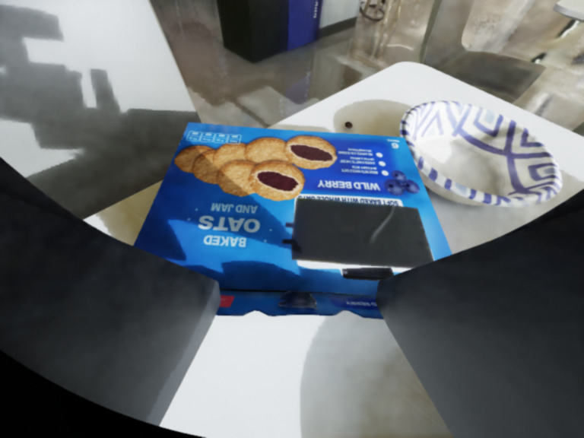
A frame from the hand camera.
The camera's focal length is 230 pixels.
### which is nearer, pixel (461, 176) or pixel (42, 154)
pixel (461, 176)

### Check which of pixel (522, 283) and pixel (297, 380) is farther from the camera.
pixel (297, 380)

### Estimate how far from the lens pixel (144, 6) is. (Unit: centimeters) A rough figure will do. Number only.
32

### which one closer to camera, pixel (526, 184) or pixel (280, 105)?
pixel (526, 184)

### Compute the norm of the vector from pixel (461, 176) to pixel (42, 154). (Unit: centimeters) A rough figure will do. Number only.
55

